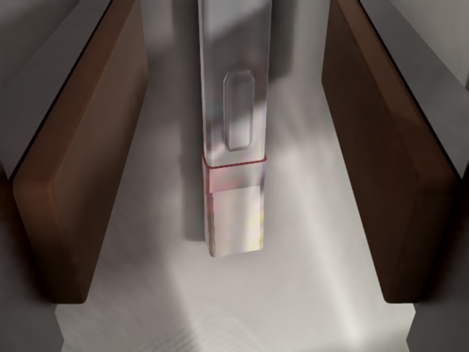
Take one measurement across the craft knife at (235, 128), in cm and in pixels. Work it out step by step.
True size ≈ 1.2 cm
Endpoints: (203, 128), (265, 128)
Size in the image = 265 − 203 = 62 px
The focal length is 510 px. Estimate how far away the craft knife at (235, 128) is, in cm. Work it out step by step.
Depth = focal length × true size ÷ size in the image = 510 × 1.2 ÷ 62 = 9.9 cm
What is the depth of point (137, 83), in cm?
7.4
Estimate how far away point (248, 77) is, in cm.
9.0
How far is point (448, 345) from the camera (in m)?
0.041
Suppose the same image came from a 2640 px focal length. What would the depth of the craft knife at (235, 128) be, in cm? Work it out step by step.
Depth = focal length × true size ÷ size in the image = 2640 × 1.2 ÷ 62 = 51.1 cm
